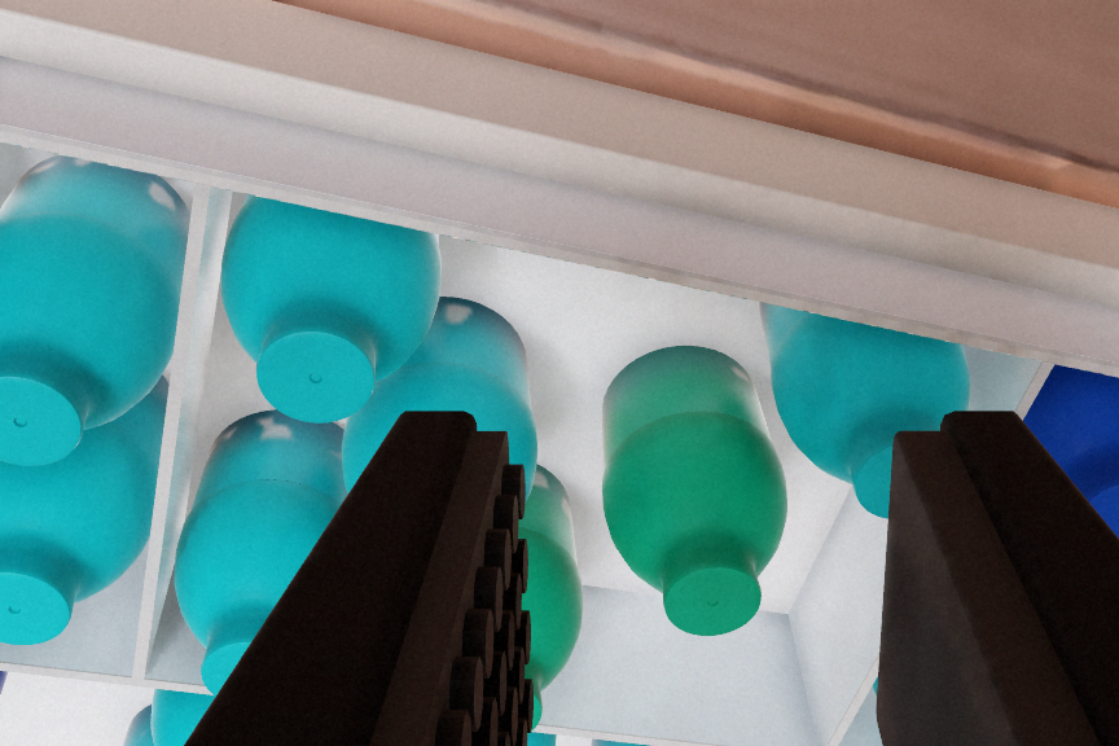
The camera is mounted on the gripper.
Query: Can you tell how far the small green container located at [692, 488] is from the camera?
Options: 18.0 cm | 9.7 cm
Result: 18.0 cm
Query: would the small green container located at [692, 488] be more than 5 cm across
Options: Yes | No
Result: No
